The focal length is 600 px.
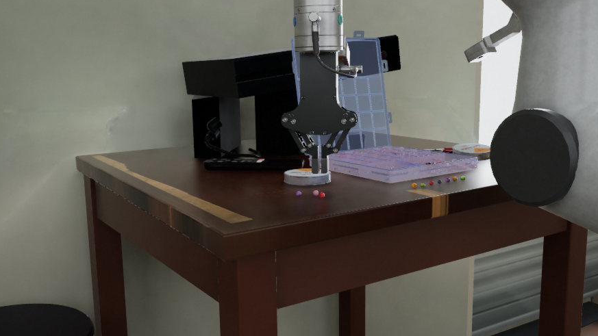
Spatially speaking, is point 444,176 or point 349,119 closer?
point 349,119

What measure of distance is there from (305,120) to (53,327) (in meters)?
0.584

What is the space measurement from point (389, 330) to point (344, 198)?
1.060 meters

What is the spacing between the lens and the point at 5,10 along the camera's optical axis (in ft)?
3.549

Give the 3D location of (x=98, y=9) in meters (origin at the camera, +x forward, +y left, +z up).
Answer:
(1.168, 0.390, 0.310)

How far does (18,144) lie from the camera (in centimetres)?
112.3

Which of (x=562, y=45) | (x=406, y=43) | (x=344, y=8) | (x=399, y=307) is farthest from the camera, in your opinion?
(x=399, y=307)

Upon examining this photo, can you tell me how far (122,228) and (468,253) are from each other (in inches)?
21.63

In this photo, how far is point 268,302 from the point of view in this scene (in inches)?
26.22

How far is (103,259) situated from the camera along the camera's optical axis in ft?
3.718

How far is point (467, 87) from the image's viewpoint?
5.690ft

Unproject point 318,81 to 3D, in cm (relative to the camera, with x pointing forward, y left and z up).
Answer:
(70.8, -2.2, 10.2)

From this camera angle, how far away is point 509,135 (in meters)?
0.653

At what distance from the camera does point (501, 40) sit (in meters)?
1.066

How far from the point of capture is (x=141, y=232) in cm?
91.4

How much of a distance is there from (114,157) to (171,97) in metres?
0.205

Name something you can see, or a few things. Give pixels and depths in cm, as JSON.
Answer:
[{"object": "black remote control", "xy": [260, 164], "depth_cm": 94.6}, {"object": "black power cable", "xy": [207, 141], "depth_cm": 104.1}]

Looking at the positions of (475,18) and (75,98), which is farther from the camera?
(475,18)
